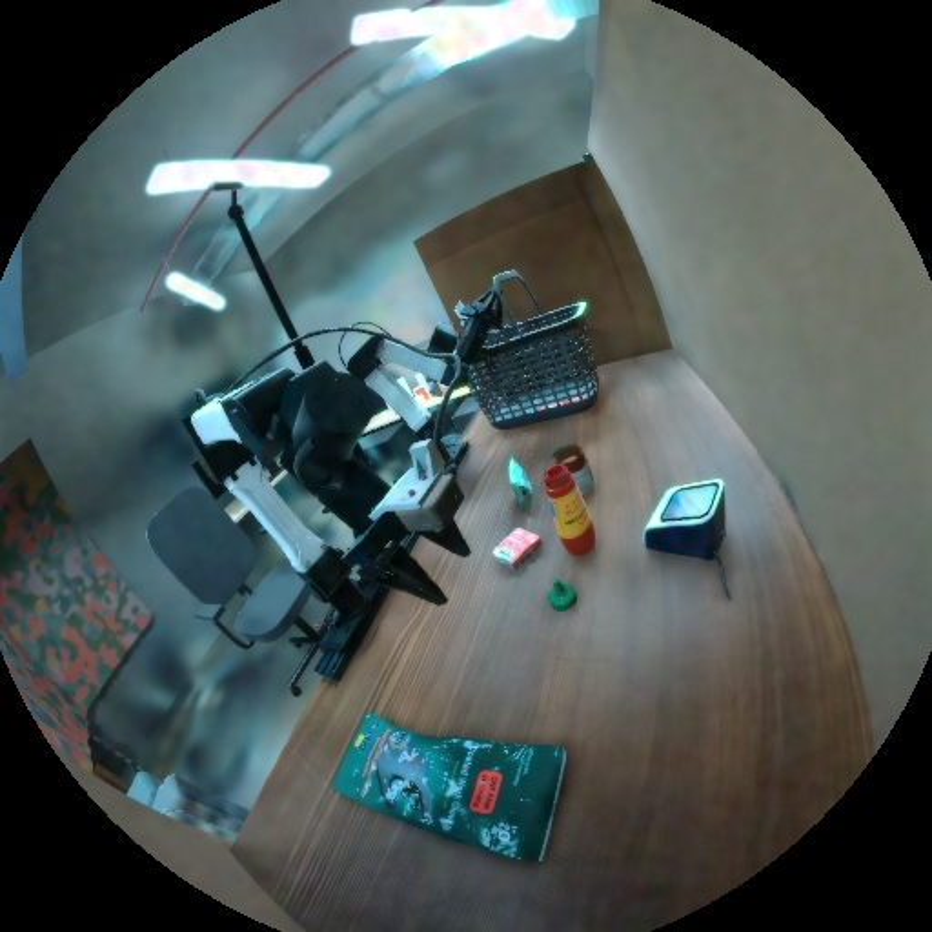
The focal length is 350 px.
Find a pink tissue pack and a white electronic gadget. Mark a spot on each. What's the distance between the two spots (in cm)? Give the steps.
Pink tissue pack: pixel (521, 550), depth ≈ 56.2 cm
White electronic gadget: pixel (687, 528), depth ≈ 37.4 cm
Gap across the image ≈ 19.9 cm
Depth gap = 56.2 − 37.4 = 18.8 cm
Total distance = √(gap across the image² + depth gap²) = √(19.9² + 18.8²) = 27.4 cm
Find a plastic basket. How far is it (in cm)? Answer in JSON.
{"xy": [512, 421], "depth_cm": 102.7}
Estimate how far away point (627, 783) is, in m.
0.212
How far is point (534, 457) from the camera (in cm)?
85.6
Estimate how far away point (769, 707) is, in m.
0.191
